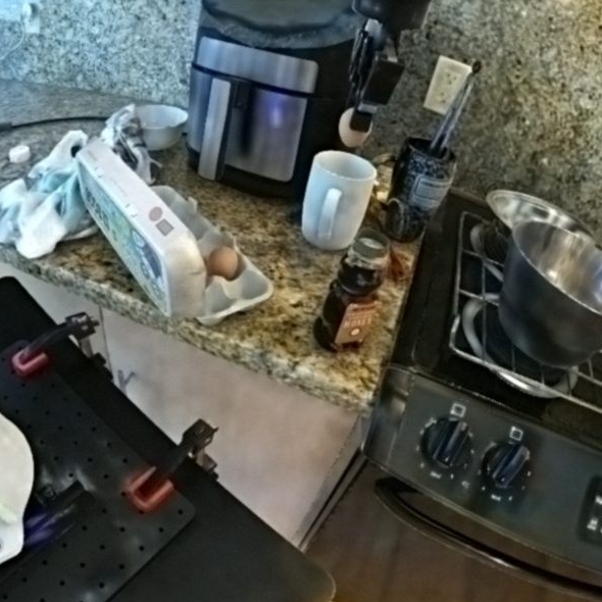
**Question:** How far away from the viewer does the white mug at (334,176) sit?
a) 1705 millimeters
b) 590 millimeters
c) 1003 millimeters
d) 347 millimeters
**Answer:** b

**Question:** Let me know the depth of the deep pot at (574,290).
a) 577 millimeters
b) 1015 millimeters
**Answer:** a

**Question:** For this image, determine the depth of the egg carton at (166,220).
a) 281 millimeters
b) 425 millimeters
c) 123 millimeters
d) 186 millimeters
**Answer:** b

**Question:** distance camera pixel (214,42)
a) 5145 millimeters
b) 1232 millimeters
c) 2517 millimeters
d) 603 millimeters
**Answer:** d

